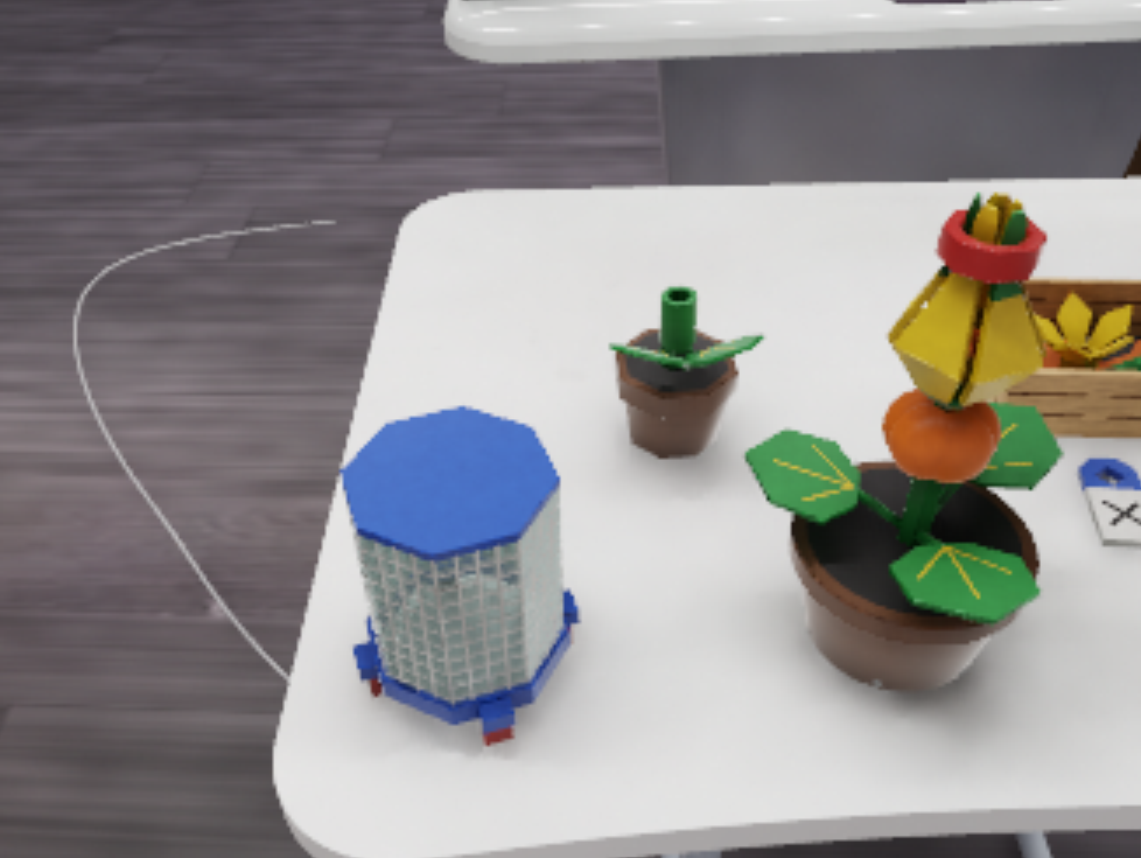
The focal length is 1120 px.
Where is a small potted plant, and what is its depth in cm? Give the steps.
Location: (663, 390)
Endpoints: (637, 446), (696, 323)
Apparent size = √((696 - 637)² + (446 - 323)²) = 136 px
True size ≈ 6.5 cm
Depth = focal length · true size / apparent size = 1120 · 6.5 / 136 = 53.5 cm
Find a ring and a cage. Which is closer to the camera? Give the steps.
Ring: at (992, 264), depth ≈ 31.3 cm
Cage: at (425, 544), depth ≈ 34.6 cm
Depths: 31.3 < 34.6
Closer to the camera: ring
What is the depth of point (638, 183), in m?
2.101
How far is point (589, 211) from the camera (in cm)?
69.2
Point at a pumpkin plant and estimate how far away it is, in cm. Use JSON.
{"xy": [964, 572], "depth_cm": 36.1}
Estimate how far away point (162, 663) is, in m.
1.293
